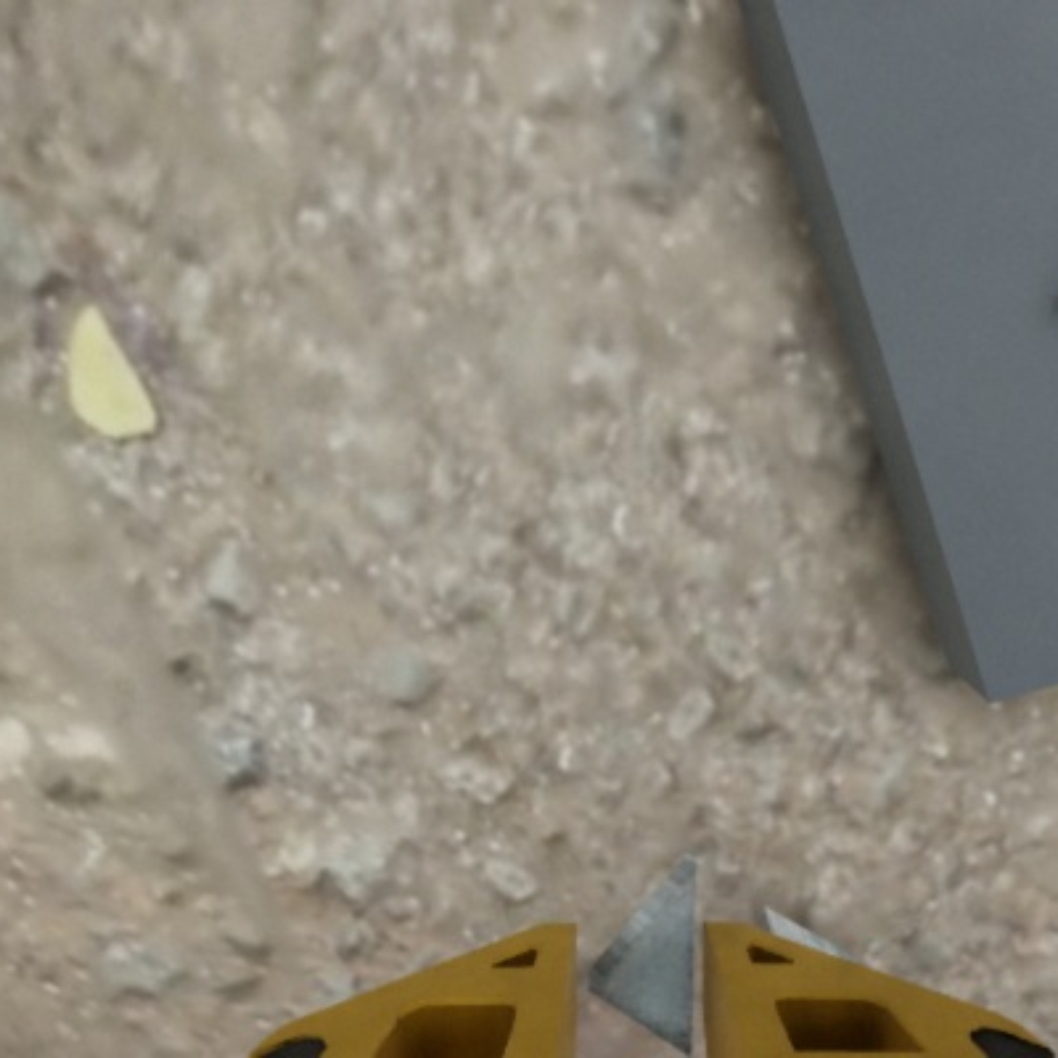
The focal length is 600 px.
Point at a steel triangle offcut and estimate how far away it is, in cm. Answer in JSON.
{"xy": [617, 977], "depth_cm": 7.5}
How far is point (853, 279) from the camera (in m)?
0.100
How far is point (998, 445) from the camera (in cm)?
10.1
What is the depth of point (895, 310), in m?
0.098
